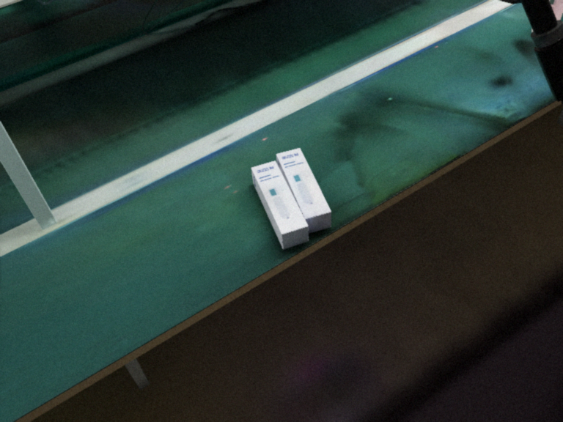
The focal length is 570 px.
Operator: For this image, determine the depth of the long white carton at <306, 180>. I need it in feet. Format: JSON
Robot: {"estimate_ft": 3.5}
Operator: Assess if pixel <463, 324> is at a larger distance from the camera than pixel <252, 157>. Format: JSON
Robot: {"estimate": true}
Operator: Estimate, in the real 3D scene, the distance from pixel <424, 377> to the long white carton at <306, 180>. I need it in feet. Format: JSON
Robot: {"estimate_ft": 2.8}
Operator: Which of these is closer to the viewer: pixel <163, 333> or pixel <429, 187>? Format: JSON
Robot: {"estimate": "pixel <163, 333>"}
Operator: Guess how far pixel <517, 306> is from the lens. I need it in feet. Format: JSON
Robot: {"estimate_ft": 5.7}
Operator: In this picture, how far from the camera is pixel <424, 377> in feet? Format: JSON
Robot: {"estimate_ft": 5.3}
